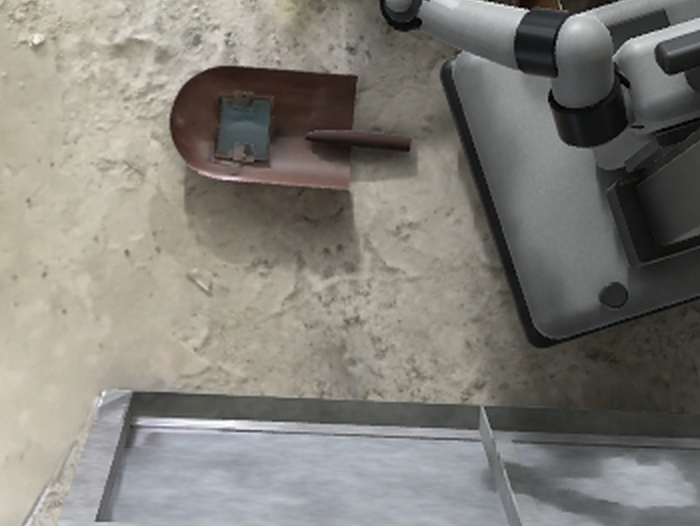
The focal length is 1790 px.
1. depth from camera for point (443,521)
2.51 m
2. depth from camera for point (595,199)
2.76 m
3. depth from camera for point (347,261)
2.93 m
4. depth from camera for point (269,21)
2.97 m
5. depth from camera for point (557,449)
2.85 m
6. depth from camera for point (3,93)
2.94 m
